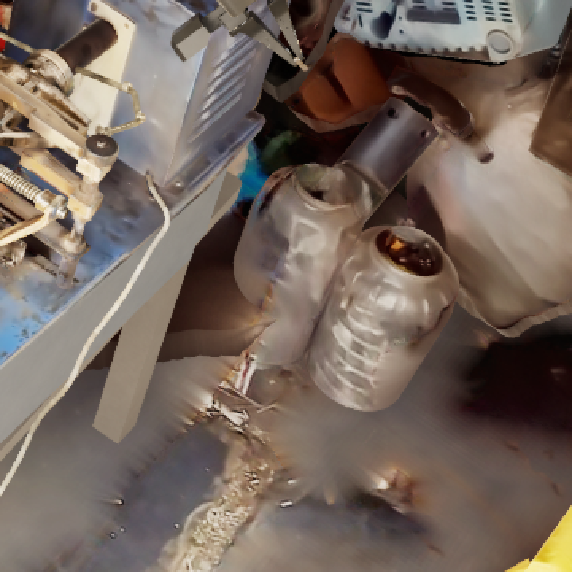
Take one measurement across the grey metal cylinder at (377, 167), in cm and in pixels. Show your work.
Physical size: about 9.6 cm
Opposite edges: (350, 144), (396, 183)
Size in pixels = sqrt((396 - 350)^2 + (183 - 144)^2) = 60 px
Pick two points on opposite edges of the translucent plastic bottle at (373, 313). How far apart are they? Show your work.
Physical size: about 18.5 cm
Opposite edges: (330, 292), (433, 343)
Size in pixels = sqrt((433 - 330)^2 + (343 - 292)^2) = 115 px
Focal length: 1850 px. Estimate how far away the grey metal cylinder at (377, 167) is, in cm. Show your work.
Distance from the camera = focal length * physical size / size in pixels = 1850 * 9.6 / 60 = 296.0 cm
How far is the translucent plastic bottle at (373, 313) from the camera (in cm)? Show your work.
Distance from the camera = focal length * physical size / size in pixels = 1850 * 18.5 / 115 = 297.6 cm
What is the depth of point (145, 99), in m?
2.092
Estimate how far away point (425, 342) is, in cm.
297.2
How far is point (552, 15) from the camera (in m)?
2.957
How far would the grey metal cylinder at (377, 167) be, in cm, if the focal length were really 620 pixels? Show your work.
Distance from the camera = focal length * physical size / size in pixels = 620 * 9.6 / 60 = 99.2 cm
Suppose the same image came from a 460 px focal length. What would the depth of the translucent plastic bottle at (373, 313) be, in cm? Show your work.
Distance from the camera = focal length * physical size / size in pixels = 460 * 18.5 / 115 = 74.0 cm
